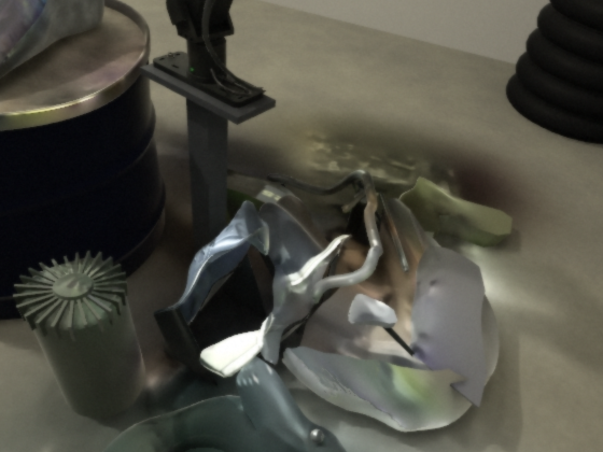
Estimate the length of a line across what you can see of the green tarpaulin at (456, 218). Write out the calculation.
Physical size ≈ 28.6 cm
Edges: (405, 191), (499, 241)
Apparent size = sqrt((499 - 405)^2 + (241 - 191)^2) = 106 px
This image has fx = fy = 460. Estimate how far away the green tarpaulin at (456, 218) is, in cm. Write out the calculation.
Depth = focal length * physical size / apparent size = 460 * 28.6 / 106 = 124.1 cm
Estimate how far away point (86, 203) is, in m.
0.825
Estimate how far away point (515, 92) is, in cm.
186.8
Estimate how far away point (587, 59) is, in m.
1.608
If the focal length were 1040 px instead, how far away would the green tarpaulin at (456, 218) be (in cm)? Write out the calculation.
Depth = focal length * physical size / apparent size = 1040 * 28.6 / 106 = 280.6 cm
